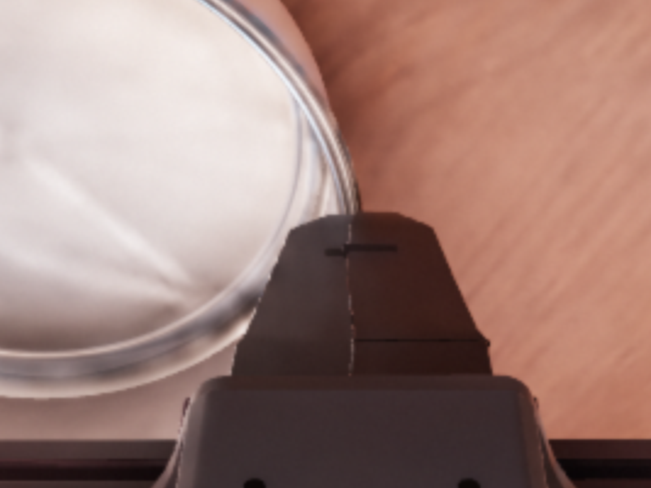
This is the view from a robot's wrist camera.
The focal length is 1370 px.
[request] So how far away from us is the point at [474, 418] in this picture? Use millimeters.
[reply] approximately 108mm
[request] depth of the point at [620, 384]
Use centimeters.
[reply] approximately 22.7cm
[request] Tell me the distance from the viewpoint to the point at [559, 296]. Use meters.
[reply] approximately 0.218m
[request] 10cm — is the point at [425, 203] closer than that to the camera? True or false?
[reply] false
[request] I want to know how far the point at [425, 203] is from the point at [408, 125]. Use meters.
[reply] approximately 0.014m
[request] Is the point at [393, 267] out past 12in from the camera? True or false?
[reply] false
